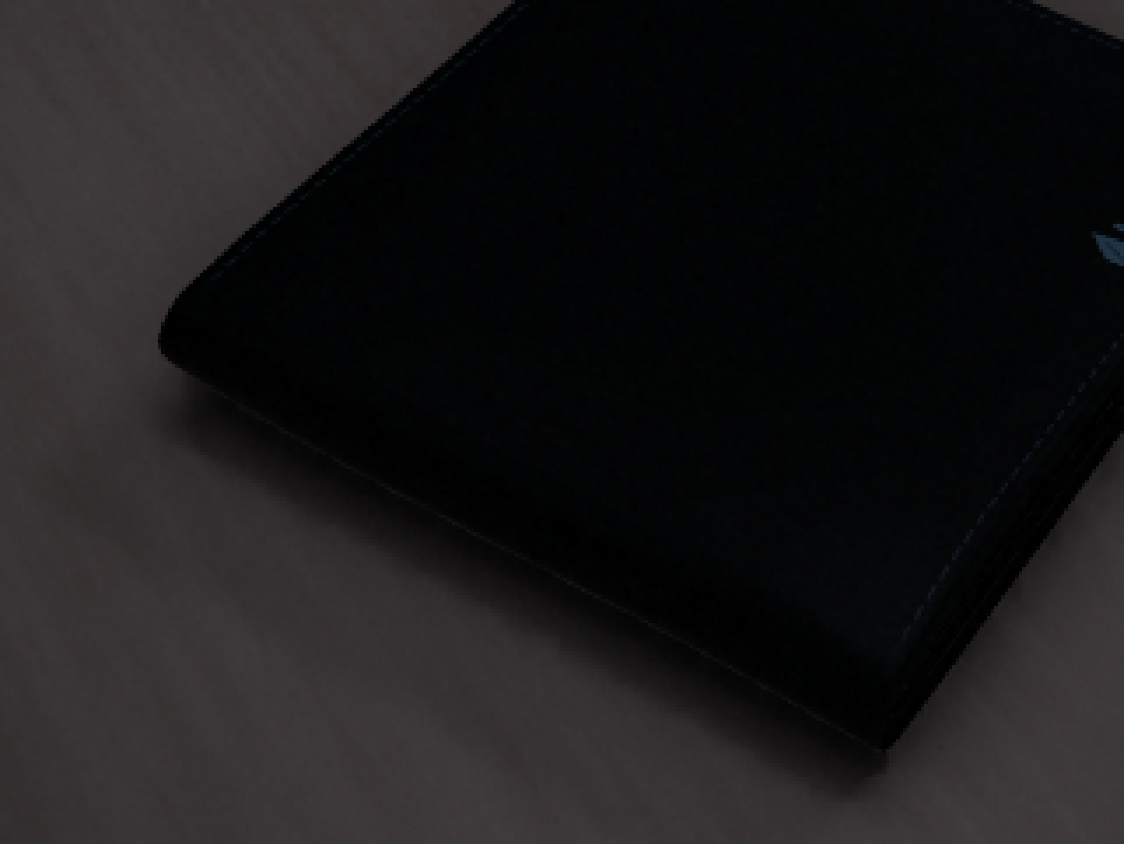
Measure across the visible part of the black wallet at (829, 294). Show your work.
Actual span ≈ 9.9 cm
Edge pixels: (424, 77), (1113, 447)
Apparent span = √((1113 - 424)² + (447 - 77)²) = 782 px
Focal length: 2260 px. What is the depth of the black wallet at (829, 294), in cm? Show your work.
Distance from the camera = focal length × actual span / apparent span = 2260 × 9.9 / 782 = 28.6 cm
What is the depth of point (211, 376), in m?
0.26
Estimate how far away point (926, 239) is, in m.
0.27
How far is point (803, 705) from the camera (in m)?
0.24
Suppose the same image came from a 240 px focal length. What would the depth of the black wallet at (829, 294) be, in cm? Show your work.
Distance from the camera = focal length × actual span / apparent span = 240 × 9.9 / 782 = 3.0 cm
